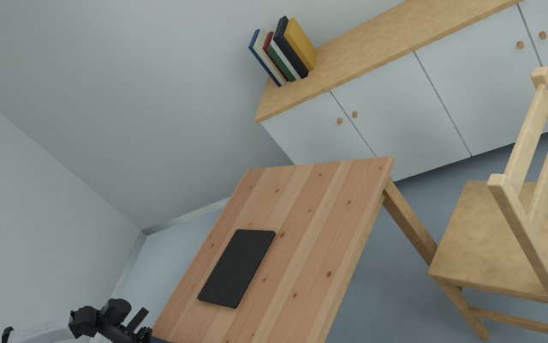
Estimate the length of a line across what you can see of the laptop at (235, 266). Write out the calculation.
Physical size ≈ 30.5 cm
Opposite edges: (216, 304), (255, 229)
Size in pixels = sqrt((255 - 216)^2 + (304 - 229)^2) = 85 px
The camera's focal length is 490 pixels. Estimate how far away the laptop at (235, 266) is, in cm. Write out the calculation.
Depth = focal length * physical size / size in pixels = 490 * 30.5 / 85 = 175.8 cm
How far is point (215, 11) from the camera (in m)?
2.495
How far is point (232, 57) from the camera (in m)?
2.667
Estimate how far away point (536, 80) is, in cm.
122.5
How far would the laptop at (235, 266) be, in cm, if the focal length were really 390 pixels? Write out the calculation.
Depth = focal length * physical size / size in pixels = 390 * 30.5 / 85 = 139.9 cm
